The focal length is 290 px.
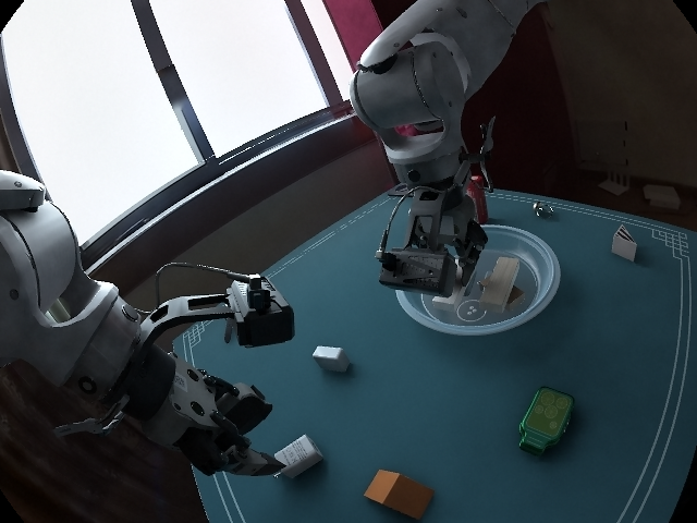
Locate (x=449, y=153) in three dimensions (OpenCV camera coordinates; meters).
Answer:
(0.094, -0.102, 0.245)

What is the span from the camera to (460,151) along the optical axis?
26.1 cm

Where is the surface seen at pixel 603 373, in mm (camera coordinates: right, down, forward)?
(264, 115, 197)

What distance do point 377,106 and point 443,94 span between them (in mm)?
66

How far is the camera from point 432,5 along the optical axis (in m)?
0.183

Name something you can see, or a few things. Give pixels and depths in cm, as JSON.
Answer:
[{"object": "orange triangle block", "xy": [412, 497], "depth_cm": 18.0}, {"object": "green case", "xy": [554, 420], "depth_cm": 17.8}, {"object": "white mahjong tile", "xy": [328, 359], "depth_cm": 33.6}, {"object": "white power adapter", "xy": [301, 460], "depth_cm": 23.6}, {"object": "light wooden block", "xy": [497, 301], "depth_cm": 30.1}, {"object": "white striped triangle block", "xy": [620, 247], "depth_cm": 28.8}]

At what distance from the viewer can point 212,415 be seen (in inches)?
6.48

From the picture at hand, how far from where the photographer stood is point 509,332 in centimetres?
29.7

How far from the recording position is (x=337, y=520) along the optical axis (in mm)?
189

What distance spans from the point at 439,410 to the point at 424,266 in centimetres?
15.2

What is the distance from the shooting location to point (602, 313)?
0.249 m

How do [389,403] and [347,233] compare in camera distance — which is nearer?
[389,403]

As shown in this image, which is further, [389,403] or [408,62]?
[389,403]

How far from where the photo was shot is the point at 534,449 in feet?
0.551

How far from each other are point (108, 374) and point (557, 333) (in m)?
0.405

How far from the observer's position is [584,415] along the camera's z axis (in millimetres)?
177

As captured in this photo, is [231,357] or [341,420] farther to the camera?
[231,357]

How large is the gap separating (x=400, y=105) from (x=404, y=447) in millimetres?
322
